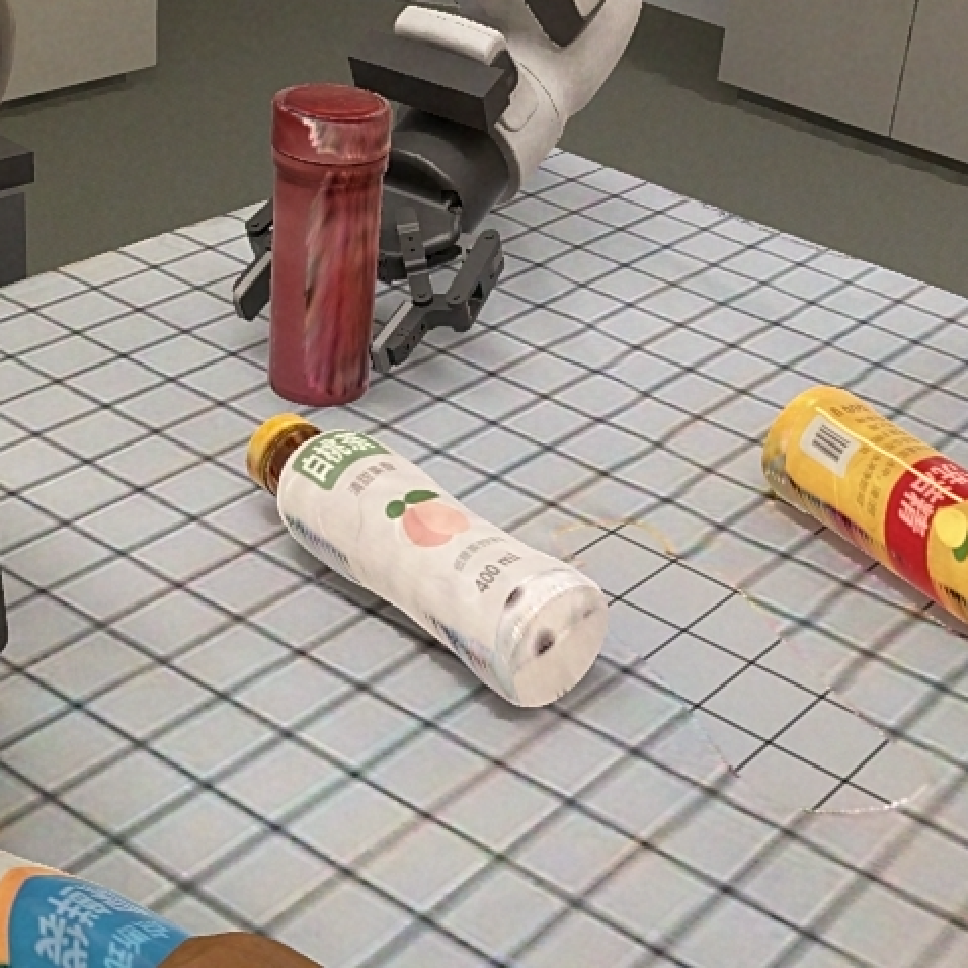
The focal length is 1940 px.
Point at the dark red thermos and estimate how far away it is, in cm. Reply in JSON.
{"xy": [331, 219], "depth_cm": 101.8}
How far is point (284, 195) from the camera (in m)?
1.02
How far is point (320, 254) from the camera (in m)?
1.03
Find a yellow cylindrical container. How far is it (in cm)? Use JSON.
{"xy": [831, 442], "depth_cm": 99.7}
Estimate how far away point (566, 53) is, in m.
1.17
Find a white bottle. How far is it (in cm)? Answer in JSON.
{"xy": [507, 608], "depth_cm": 82.7}
